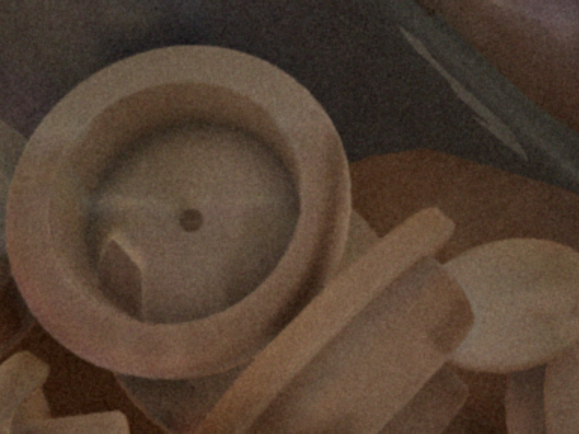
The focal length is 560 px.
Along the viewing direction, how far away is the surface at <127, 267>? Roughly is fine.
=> I'd say 14 centimetres.
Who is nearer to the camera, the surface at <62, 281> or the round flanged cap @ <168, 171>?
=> Going with the surface at <62, 281>.
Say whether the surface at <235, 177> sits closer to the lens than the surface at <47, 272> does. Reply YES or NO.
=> NO
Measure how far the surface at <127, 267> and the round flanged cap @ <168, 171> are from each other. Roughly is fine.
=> It's about 3 centimetres.
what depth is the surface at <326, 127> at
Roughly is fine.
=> I'd say 13 centimetres.
